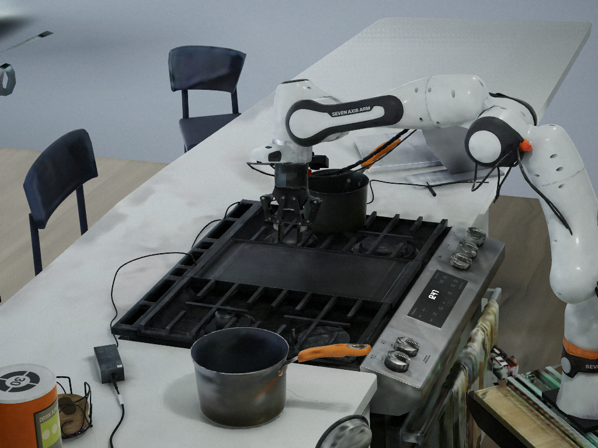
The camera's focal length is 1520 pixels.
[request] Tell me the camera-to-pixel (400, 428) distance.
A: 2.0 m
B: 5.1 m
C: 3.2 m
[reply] C
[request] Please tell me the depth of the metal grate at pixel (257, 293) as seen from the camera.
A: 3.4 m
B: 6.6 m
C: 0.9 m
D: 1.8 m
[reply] A
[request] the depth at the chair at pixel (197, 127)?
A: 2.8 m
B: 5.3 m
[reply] B
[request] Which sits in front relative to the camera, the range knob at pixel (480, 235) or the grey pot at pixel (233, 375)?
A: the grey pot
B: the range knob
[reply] A
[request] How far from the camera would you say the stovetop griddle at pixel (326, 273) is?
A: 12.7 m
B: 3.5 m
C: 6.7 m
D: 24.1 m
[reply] B
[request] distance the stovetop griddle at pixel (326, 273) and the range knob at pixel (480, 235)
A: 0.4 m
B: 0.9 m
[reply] A
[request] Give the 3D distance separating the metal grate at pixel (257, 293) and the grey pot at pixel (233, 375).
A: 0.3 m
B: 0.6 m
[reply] B
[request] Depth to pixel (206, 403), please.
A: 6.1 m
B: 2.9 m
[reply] B
